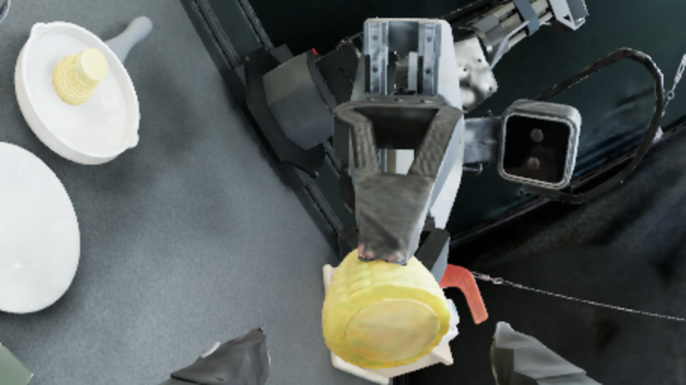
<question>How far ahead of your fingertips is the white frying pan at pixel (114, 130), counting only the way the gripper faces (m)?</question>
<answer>0.174 m forward.</answer>
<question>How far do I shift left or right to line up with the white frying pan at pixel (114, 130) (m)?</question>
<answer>Best guess: 0.208 m left.</answer>
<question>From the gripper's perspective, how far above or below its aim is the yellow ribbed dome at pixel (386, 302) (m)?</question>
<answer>Shift 0.010 m up to line up.</answer>
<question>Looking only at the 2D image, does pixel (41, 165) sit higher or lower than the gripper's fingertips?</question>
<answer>Pixel (41, 165) is higher in the 2D image.</answer>
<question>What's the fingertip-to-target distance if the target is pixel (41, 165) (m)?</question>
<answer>I'd put it at 0.235 m.</answer>
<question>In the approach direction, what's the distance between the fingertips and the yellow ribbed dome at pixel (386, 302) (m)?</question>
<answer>Close to 0.005 m.</answer>
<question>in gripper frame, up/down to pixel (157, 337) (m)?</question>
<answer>Go 0.128 m down.</answer>
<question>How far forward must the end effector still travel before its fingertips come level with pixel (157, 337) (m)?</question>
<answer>About 0.090 m, forward only.</answer>
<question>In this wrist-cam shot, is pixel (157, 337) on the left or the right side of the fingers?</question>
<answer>Easy: left.</answer>
